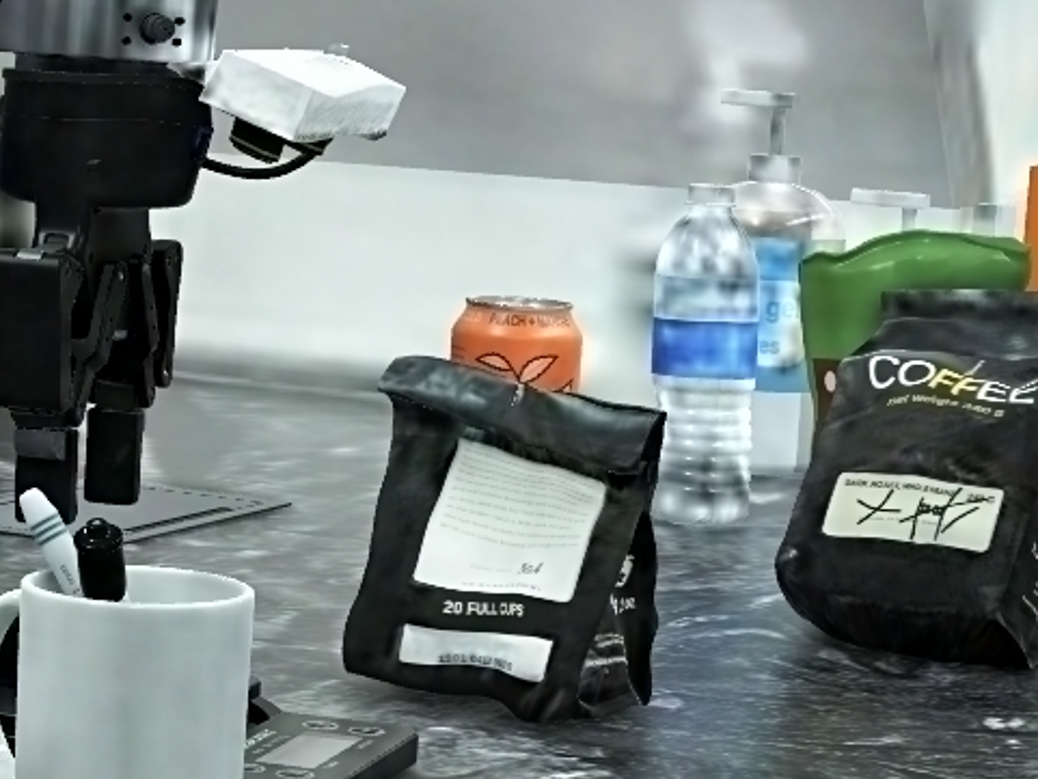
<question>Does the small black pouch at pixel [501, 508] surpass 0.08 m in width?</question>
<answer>Yes.</answer>
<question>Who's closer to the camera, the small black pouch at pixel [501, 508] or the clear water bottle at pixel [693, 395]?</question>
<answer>The small black pouch.</answer>
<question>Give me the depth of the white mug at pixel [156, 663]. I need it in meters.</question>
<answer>~1.2 m.</answer>
